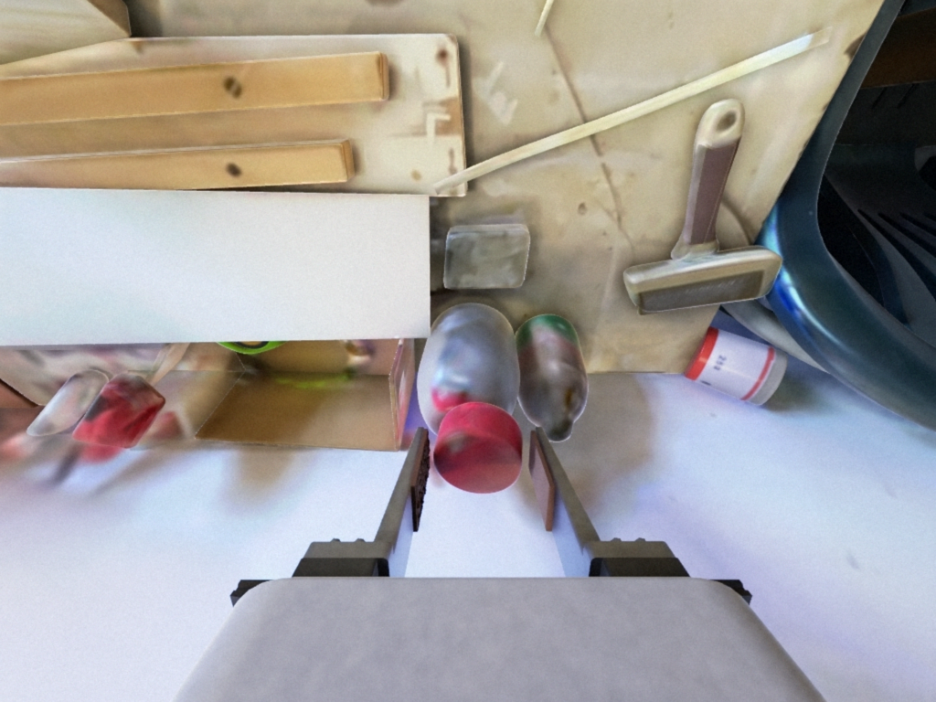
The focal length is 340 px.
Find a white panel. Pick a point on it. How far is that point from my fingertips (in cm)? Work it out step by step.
Where the fingertips would meet: at (479, 448), depth ≈ 19.2 cm
White panel: at (186, 268), depth ≈ 21.4 cm
Forward = object depth − fingertip depth = 21.4 − 19.2 = 2.2 cm
Right of the fingertips ≈ -18.7 cm
Down from the fingertips ≈ -10.8 cm
Distance = √(forward² + right² + down²) = √(2.2² + (-18.7)² + (-10.8)²) = 21.7 cm
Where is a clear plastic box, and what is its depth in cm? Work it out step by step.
Pixel: (471, 268)
Edges: (445, 257), (528, 255)
Size in the image = √((528 − 445)² + (257 − 255)²) = 83 px
Real size ≈ 5.9 cm
Distance from the camera = focal length × real size / size in the image = 340 × 5.9 / 83 = 24.2 cm
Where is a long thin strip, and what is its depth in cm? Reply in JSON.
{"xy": [622, 115], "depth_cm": 19.9}
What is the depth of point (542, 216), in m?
0.240
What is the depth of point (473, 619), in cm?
8.2
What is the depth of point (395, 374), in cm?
22.3
